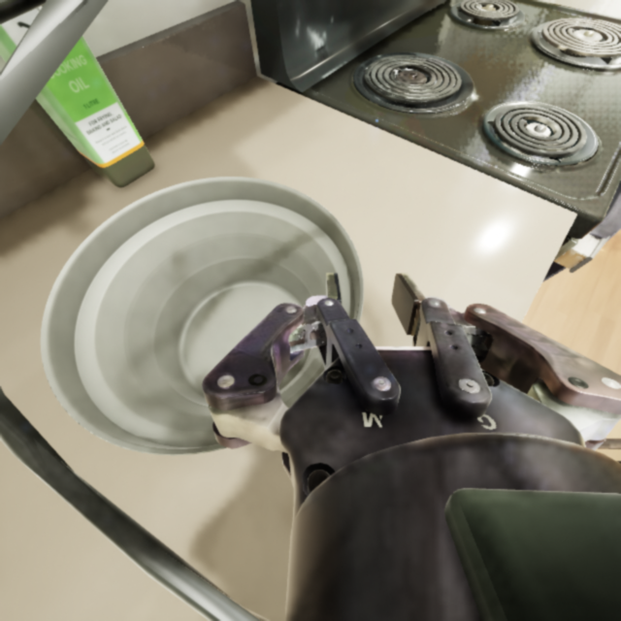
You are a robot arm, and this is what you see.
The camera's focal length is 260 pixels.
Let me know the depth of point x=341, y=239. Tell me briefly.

The z-distance from the camera to point x=341, y=239 is 8.3 inches.

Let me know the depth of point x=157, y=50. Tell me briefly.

The z-distance from the camera to point x=157, y=50 is 15.8 inches.

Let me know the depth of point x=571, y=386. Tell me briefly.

The z-distance from the camera to point x=571, y=386 is 3.2 inches.

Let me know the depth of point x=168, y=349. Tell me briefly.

The z-distance from the camera to point x=168, y=349 is 10.4 inches.

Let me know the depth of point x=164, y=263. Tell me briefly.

The z-distance from the camera to point x=164, y=263 is 9.9 inches.

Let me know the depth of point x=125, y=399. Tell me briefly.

The z-distance from the camera to point x=125, y=399 is 7.0 inches.

